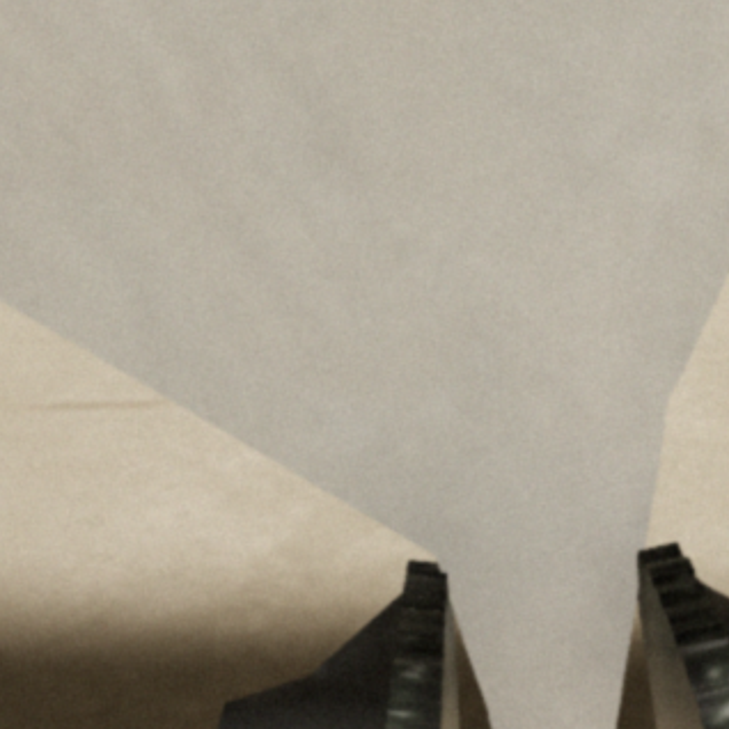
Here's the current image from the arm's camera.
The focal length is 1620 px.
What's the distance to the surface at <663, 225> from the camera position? Roughly 12.3 cm.
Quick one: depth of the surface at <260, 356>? Roughly 11.3 cm.
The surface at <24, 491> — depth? Roughly 22.5 cm.
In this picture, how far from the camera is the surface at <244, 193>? Roughly 10.7 cm.
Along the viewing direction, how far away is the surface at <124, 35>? Roughly 9.8 cm.
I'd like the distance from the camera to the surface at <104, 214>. Roughly 10.5 cm.
